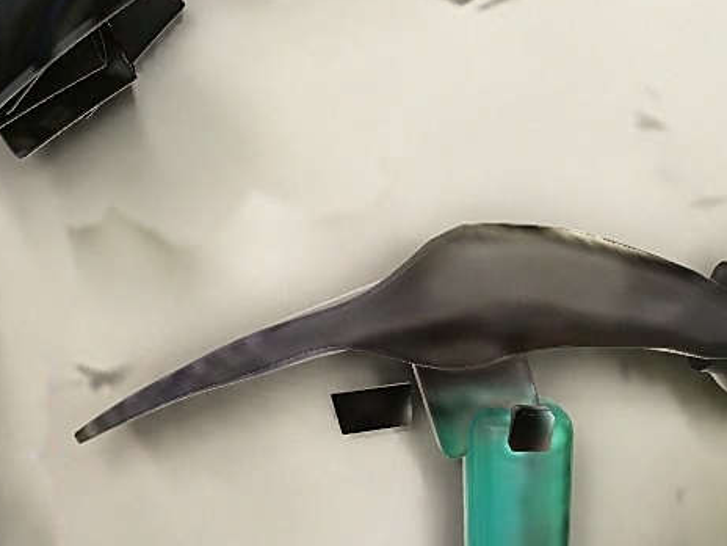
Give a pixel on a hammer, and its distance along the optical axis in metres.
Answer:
(614,292), 0.086 metres

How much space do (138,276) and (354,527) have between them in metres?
0.067

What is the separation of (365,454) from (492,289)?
0.143ft

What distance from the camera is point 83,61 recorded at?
9.1 cm

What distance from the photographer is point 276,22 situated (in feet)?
0.371

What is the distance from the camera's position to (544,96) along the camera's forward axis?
112 mm

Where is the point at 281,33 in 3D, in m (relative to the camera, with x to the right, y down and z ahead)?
(-0.020, -0.051, 0.113)

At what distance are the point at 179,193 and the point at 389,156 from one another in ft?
0.140

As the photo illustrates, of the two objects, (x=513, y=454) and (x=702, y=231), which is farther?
(x=702, y=231)

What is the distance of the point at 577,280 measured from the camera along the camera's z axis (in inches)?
3.37

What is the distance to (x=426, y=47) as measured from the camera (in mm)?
113

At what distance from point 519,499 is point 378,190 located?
0.064 meters

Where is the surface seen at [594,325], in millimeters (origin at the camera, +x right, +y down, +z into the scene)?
(38, 8, 85)

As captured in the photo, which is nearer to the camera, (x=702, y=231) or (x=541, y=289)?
(x=541, y=289)

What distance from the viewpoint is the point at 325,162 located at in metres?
0.111

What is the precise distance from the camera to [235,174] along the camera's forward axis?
0.362 ft

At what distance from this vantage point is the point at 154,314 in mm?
108
